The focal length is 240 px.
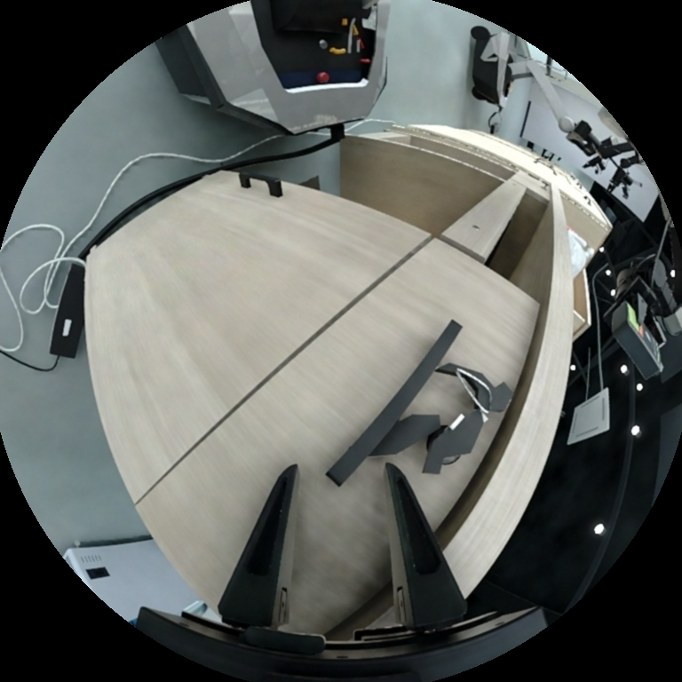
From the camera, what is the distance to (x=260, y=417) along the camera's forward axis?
0.123 metres

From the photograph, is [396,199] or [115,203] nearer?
[115,203]

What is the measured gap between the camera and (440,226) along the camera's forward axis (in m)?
0.683

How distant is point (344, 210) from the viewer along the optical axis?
0.798ft

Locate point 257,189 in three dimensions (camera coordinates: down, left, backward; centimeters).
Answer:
(-22.1, 12.1, -29.3)

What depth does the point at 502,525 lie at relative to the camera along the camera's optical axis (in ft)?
0.242

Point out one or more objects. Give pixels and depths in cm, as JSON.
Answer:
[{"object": "pale wooden panel", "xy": [474, 238], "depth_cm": 21.4}]

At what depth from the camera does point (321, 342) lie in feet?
0.492

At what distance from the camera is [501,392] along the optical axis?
0.111 m

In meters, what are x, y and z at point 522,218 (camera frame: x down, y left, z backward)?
(-0.331, -0.492, -0.470)

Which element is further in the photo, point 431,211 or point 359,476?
point 431,211

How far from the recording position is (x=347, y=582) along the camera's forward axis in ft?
0.248

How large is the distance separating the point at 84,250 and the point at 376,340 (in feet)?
2.070

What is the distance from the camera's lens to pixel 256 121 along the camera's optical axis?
11.00 inches

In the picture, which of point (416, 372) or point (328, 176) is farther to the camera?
point (328, 176)

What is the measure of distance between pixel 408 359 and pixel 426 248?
12.3 cm

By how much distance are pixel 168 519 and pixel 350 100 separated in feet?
2.240

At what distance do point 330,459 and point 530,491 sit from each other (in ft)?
0.356
